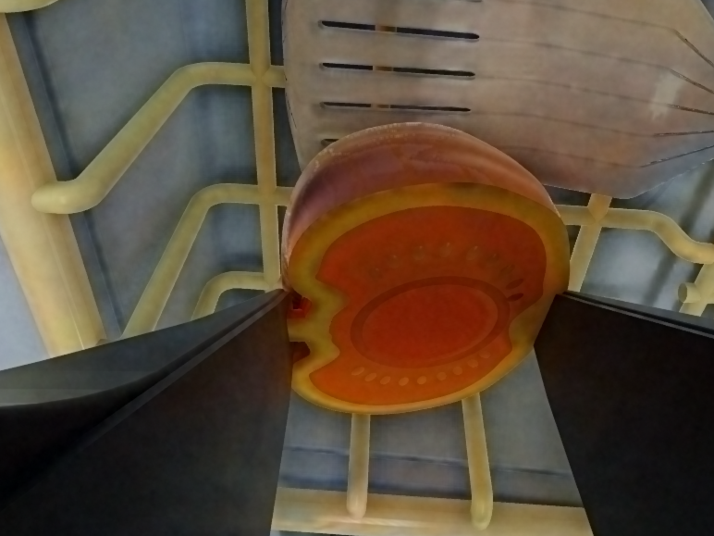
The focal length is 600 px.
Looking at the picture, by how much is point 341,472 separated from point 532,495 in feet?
0.13

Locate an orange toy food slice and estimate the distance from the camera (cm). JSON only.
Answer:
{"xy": [445, 255], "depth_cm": 8.5}

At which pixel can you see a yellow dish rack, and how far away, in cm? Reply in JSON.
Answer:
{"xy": [45, 264], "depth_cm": 8.5}

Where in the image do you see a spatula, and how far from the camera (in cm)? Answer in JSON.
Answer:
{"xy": [569, 84], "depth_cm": 9.9}

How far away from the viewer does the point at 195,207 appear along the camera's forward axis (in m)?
0.13

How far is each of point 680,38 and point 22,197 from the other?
9.3cm

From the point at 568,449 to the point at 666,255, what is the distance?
78mm

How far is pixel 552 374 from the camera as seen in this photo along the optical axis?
9.6 centimetres

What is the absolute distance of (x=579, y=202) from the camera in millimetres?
142

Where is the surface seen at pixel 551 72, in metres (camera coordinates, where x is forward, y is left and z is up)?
(0.100, -0.032, 0.033)

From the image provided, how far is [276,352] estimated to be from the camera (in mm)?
82

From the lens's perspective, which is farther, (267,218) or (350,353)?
(267,218)

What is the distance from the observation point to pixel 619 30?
9.0cm

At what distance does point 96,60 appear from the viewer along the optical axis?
0.09 metres

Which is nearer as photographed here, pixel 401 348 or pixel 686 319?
pixel 686 319

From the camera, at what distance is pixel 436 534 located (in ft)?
0.40

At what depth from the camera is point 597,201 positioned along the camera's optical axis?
0.13 m

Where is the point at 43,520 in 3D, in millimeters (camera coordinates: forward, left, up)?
(24, 13, -10)

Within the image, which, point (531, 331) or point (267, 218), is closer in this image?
point (531, 331)
